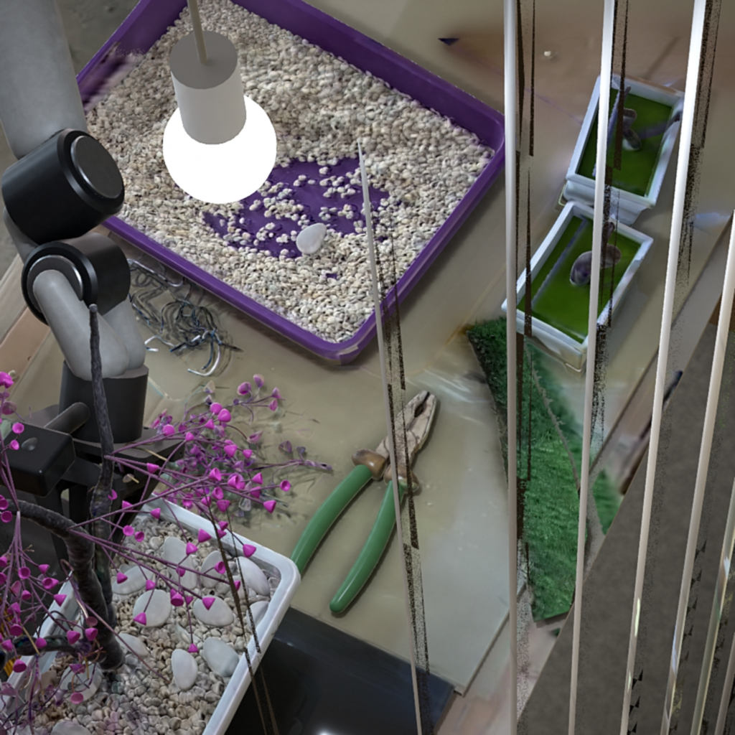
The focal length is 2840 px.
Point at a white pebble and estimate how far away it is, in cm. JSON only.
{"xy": [225, 656], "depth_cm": 191.5}
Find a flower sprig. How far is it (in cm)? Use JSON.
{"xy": [258, 380], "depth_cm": 211.3}
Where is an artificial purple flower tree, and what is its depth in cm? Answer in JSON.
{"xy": [90, 593], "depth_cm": 183.0}
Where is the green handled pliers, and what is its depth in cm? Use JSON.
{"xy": [328, 509], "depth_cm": 207.3}
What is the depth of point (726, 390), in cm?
303.0
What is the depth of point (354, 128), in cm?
221.6
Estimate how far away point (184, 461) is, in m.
2.089
